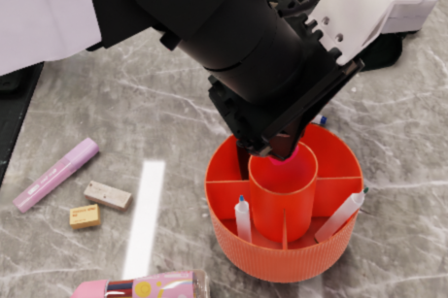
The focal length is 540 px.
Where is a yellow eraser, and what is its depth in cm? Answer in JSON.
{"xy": [88, 218], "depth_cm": 60.3}
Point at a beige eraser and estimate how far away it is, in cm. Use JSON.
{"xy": [109, 198], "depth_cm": 61.7}
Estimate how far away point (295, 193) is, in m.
0.472
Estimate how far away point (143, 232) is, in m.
0.601
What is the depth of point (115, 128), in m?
0.689
